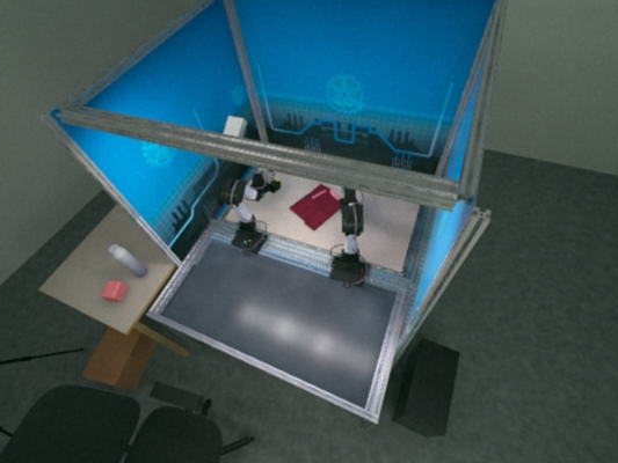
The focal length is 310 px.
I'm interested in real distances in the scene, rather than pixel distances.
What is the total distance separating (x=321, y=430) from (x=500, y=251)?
188.9 cm

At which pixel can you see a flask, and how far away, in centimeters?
(131, 266), 162.5 centimeters

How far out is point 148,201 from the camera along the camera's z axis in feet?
4.704

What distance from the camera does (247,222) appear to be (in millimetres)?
1684

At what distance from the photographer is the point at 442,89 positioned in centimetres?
154.0

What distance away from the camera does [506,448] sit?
1800 millimetres

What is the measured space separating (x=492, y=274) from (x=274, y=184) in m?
1.805

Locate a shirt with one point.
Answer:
(324, 207)

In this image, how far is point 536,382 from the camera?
6.472ft

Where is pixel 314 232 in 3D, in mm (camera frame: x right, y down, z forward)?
(32, 3, 1817)

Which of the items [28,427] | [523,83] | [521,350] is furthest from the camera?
[523,83]

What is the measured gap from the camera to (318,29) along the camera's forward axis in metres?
1.525

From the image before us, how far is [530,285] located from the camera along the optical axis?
2.325 m

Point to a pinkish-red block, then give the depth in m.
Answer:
[111,291], 1.608 m

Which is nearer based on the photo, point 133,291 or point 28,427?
point 28,427

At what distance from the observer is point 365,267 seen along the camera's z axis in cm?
162.9

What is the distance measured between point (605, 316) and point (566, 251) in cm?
51.2

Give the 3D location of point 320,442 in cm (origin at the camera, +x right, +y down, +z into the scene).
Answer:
(6.8, 129.2, 187.8)

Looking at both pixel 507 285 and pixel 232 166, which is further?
pixel 507 285

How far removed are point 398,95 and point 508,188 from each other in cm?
182.1
